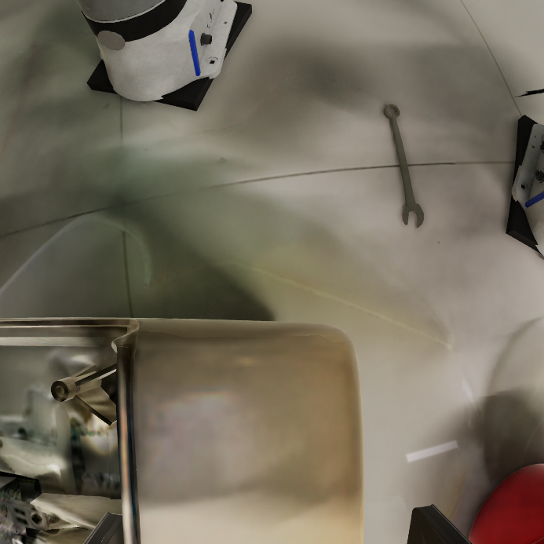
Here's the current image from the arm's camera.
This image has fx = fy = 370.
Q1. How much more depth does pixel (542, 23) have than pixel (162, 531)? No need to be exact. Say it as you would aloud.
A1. Seventeen inches.

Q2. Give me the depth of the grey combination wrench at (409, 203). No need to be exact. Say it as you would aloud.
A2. Seventeen inches.

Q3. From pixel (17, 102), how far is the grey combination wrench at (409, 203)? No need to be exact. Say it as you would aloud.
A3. Twenty-three inches.

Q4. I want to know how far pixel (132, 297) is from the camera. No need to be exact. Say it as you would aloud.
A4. Sixteen inches.

